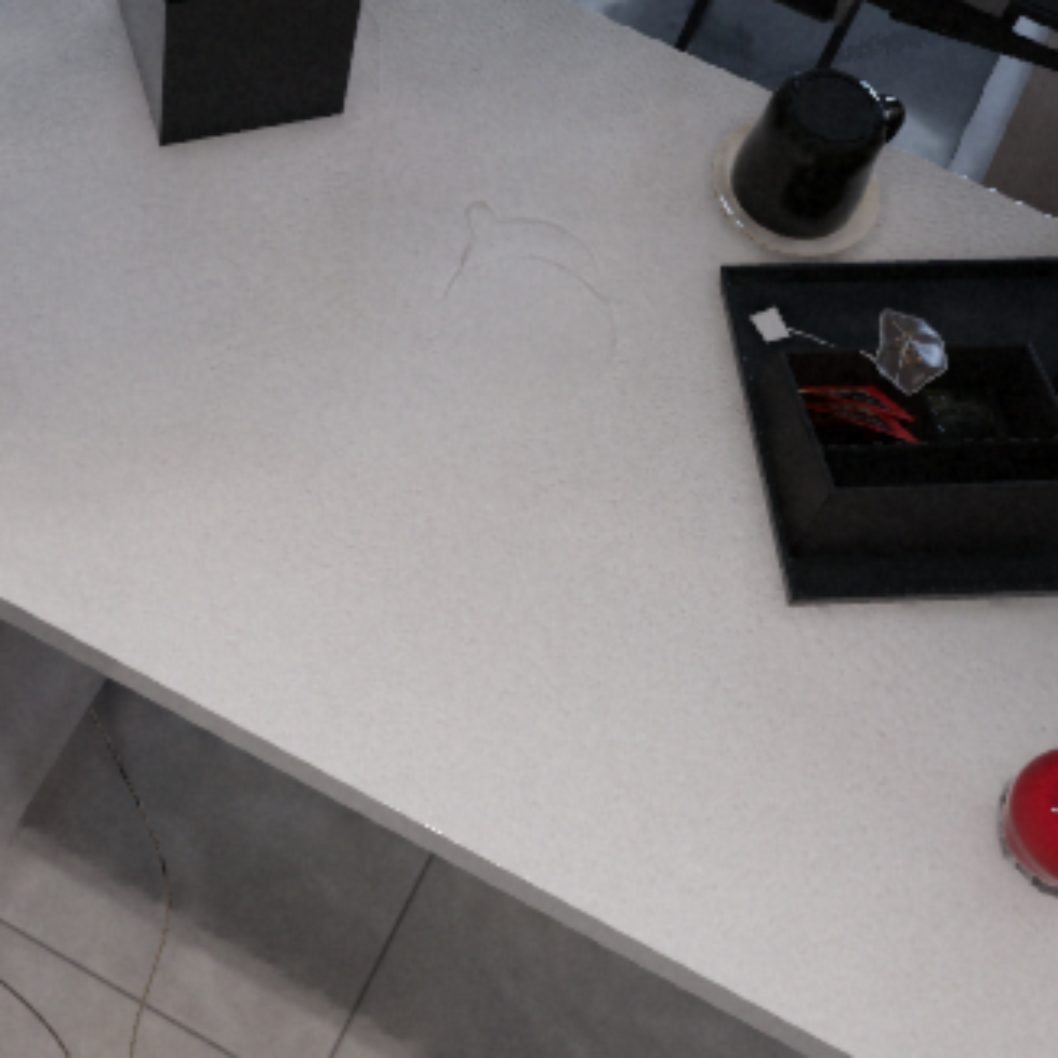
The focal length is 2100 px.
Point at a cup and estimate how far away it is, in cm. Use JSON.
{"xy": [842, 137], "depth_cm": 134.2}
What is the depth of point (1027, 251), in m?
1.425
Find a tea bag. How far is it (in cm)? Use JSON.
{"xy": [910, 345], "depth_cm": 127.8}
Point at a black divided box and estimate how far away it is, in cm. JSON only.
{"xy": [959, 488], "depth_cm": 122.1}
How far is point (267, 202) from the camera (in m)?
1.410
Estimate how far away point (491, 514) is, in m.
1.297
